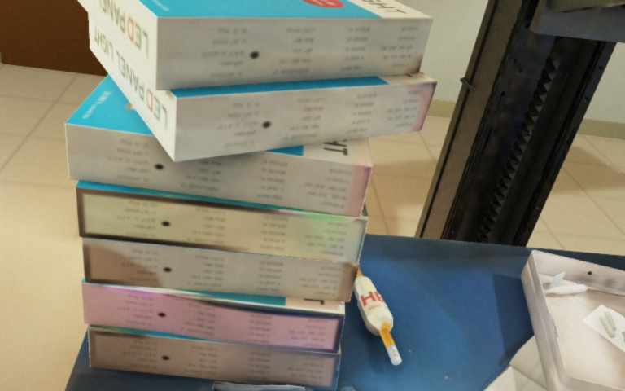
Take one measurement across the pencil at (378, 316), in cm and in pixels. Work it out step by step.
Physical size ≈ 2.3 cm
Edge pixels: (365, 323), (389, 311)
Apparent size = sqrt((389 - 365)^2 + (323 - 311)^2) = 27 px
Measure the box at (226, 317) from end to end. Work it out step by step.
Physical size ≈ 17.6 cm
Edge pixels: (82, 304), (342, 328)
Apparent size = sqrt((342 - 82)^2 + (328 - 304)^2) = 261 px
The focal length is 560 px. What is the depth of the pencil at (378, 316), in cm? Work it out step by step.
Depth = focal length * physical size / apparent size = 560 * 2.3 / 27 = 47.7 cm
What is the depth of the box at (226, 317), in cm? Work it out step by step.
Depth = focal length * physical size / apparent size = 560 * 17.6 / 261 = 37.8 cm
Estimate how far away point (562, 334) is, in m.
0.482
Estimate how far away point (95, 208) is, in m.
0.334
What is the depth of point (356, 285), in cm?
50.1
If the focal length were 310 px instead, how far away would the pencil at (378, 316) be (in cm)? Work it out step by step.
Depth = focal length * physical size / apparent size = 310 * 2.3 / 27 = 26.4 cm
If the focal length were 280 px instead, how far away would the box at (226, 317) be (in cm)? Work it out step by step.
Depth = focal length * physical size / apparent size = 280 * 17.6 / 261 = 18.9 cm
